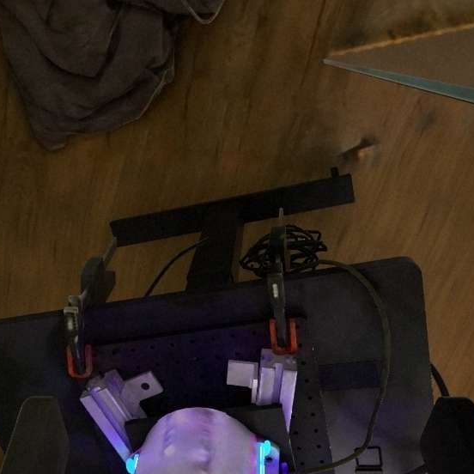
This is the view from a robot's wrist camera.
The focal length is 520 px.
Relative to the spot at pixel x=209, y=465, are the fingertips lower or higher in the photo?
Higher
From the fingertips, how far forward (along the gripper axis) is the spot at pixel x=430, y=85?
340 millimeters
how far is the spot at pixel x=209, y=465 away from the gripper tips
449 millimeters
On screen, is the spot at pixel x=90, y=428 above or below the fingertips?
Below
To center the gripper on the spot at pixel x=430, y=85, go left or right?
Right
